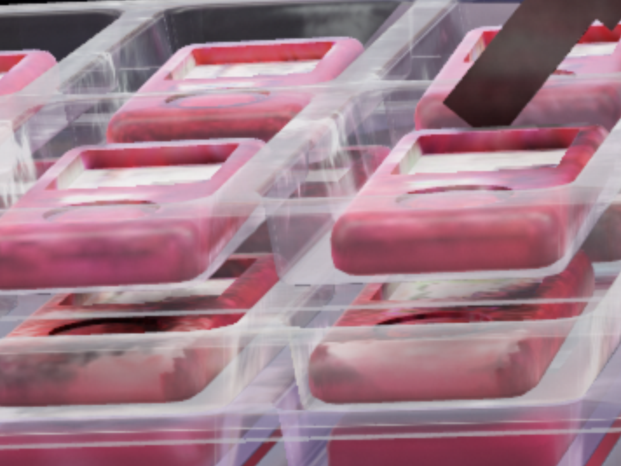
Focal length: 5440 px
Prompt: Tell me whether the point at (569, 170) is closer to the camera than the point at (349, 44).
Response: Yes

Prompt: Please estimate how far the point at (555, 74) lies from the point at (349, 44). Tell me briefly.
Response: Close to 0.08 m.

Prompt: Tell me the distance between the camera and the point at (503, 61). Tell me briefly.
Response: Estimated at 1.28 m.

